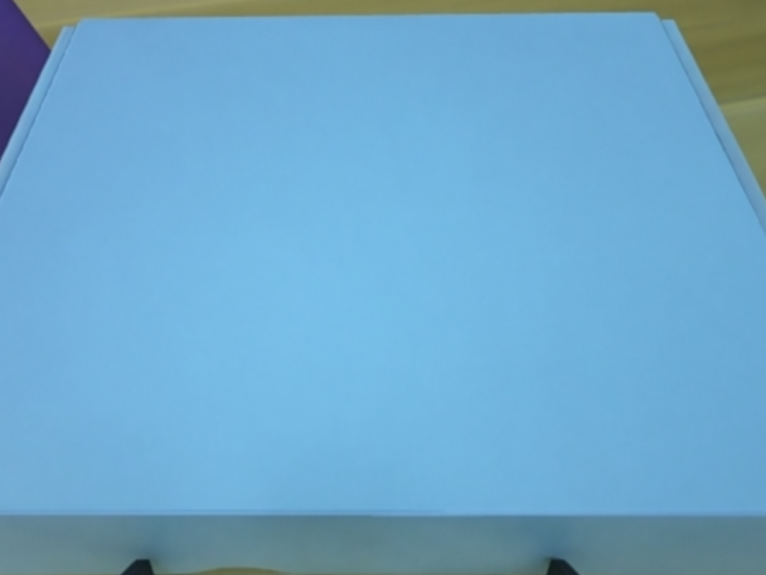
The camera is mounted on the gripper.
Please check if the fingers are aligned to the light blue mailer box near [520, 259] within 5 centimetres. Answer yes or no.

no

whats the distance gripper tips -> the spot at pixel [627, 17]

approximately 20.1 centimetres

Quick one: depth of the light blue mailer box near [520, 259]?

approximately 10.3 centimetres

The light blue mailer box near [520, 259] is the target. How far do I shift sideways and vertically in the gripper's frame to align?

right 4.4 centimetres; up 7.2 centimetres

